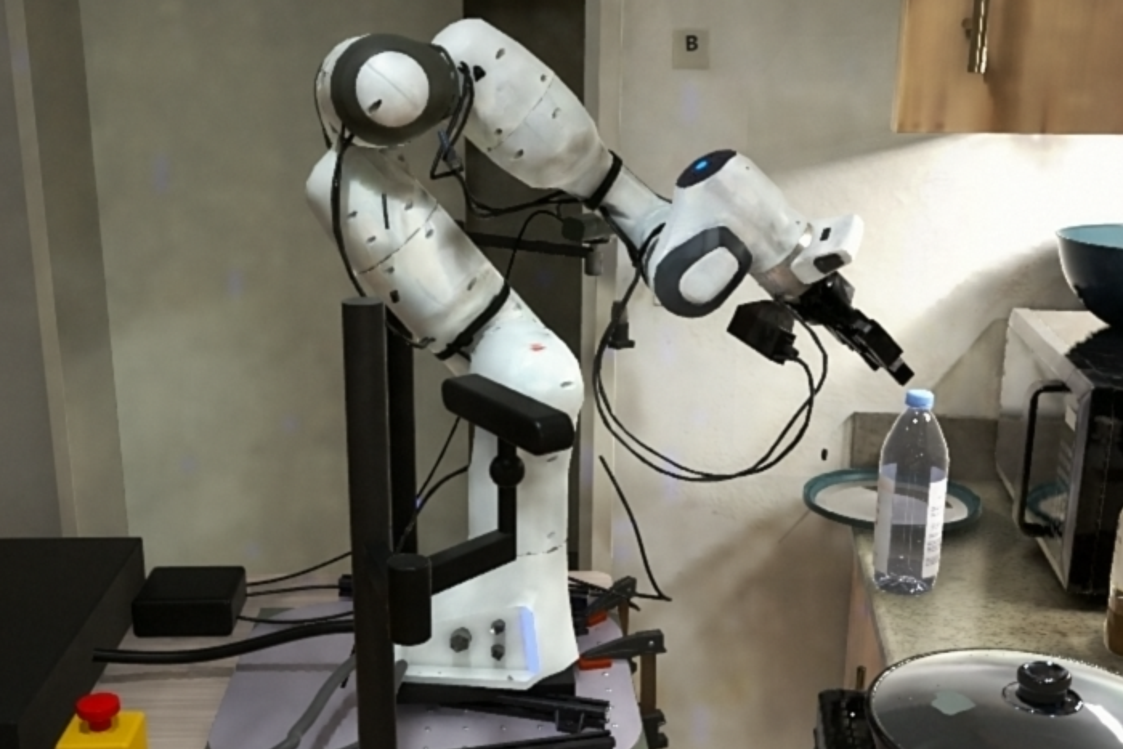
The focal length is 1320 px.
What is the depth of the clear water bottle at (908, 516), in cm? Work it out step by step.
Real span ≈ 23.6 cm
Edge pixels: (901, 596), (919, 407)
Span in the image = √((919 − 901)² + (596 − 407)²) = 190 px
Distance from the camera = focal length × real span ÷ span in the image = 1320 × 23.6 ÷ 190 = 164.0 cm
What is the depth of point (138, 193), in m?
2.324
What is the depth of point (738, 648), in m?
2.210
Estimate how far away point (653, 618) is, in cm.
220.7
